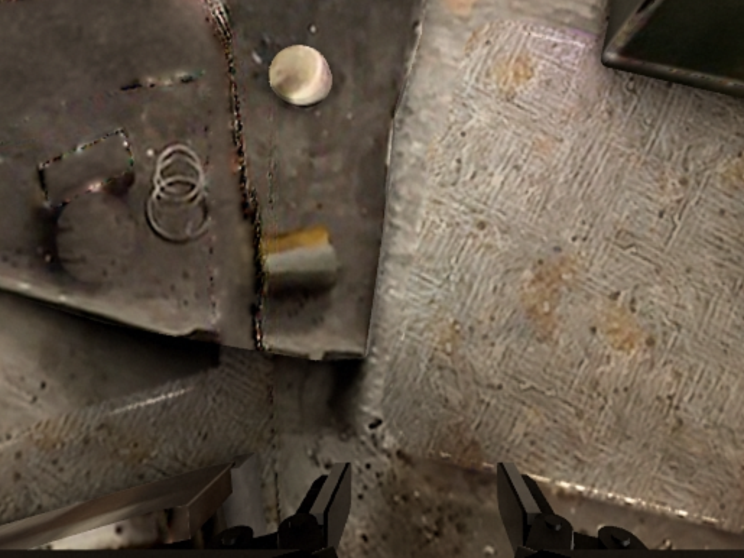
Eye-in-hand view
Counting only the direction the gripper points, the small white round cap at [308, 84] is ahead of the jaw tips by 5.5 cm.
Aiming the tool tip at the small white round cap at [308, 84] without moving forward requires 7.7 cm to the left and 22.5 cm up.
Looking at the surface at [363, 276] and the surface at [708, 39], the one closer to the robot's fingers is the surface at [363, 276].
